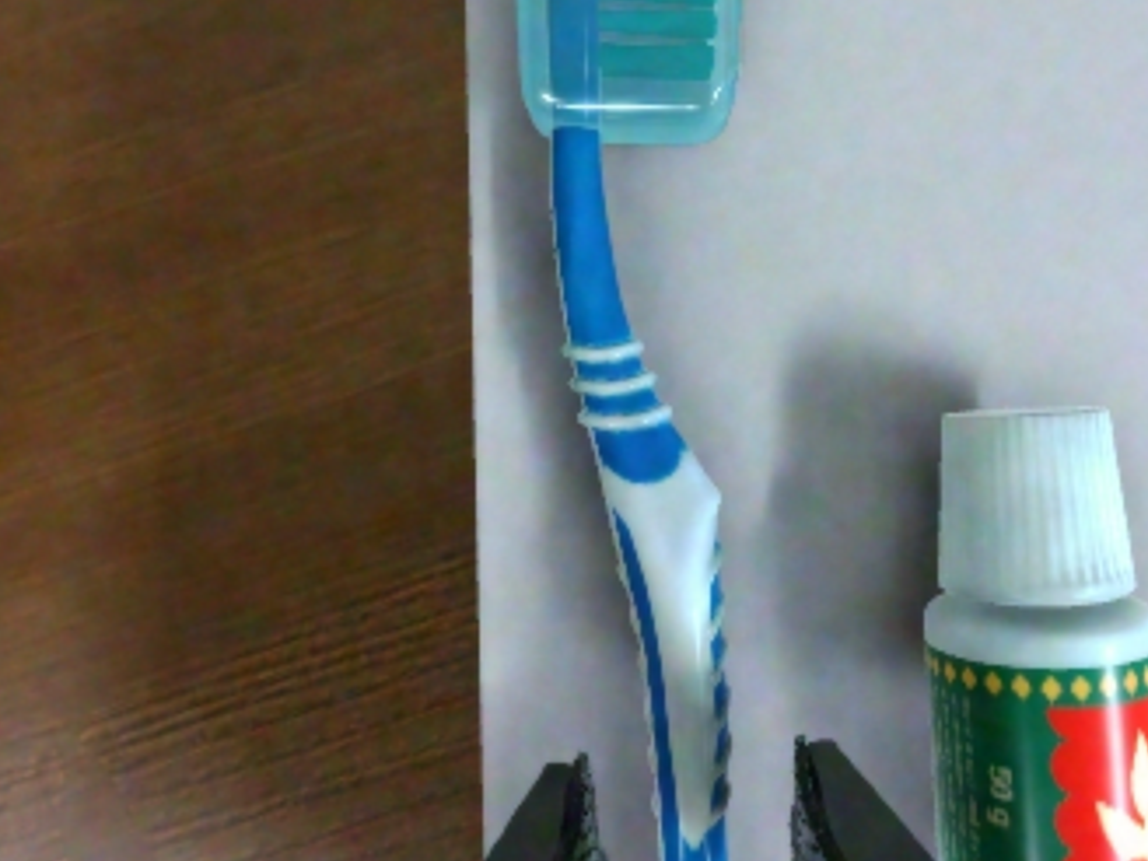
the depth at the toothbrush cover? 9cm
